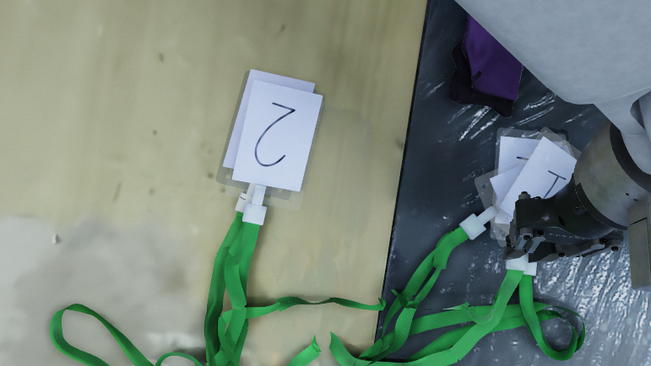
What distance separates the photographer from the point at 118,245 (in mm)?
622

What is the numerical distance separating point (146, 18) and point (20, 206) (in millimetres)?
222

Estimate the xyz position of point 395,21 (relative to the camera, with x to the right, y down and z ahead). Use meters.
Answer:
(0.074, -0.172, 0.662)

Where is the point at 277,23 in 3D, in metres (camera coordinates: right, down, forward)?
(-0.050, -0.166, 0.651)

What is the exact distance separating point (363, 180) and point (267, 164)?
0.100 metres

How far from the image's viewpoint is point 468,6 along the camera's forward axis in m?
0.275

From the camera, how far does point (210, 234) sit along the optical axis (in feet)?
2.071

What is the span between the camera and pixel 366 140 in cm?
65.2

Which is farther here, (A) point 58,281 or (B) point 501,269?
(B) point 501,269

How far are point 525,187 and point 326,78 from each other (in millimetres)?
233

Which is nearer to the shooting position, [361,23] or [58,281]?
[58,281]

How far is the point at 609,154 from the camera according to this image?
39.4 centimetres

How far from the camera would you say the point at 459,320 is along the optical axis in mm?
646

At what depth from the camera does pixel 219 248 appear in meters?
0.629

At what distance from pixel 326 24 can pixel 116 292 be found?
343 mm

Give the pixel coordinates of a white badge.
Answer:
(282,169)

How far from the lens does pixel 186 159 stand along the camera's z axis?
63.4cm
